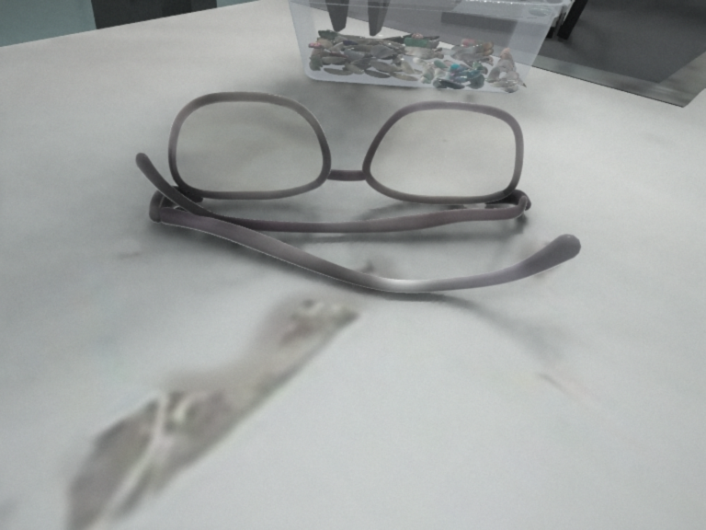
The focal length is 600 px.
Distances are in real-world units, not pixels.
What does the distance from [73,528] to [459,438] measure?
0.091 metres

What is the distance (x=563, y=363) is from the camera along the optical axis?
0.176 m

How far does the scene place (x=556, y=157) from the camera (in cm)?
29.3

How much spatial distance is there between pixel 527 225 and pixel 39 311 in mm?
177

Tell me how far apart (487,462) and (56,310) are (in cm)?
13.4

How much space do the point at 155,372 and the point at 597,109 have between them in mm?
299

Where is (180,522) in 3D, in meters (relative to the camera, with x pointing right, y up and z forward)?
(-0.037, -0.056, 0.130)

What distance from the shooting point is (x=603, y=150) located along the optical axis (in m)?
0.304

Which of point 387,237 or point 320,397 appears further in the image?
point 387,237

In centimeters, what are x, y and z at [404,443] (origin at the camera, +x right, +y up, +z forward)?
(1.3, -4.5, 15.0)

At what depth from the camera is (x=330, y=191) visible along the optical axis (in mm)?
253

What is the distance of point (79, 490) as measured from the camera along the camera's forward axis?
0.441ft

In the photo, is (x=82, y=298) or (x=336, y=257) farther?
(x=336, y=257)

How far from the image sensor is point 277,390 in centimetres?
16.2

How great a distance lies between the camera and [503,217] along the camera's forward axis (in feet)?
0.759

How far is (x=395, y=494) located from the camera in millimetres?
138

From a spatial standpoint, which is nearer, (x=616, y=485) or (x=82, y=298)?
(x=616, y=485)
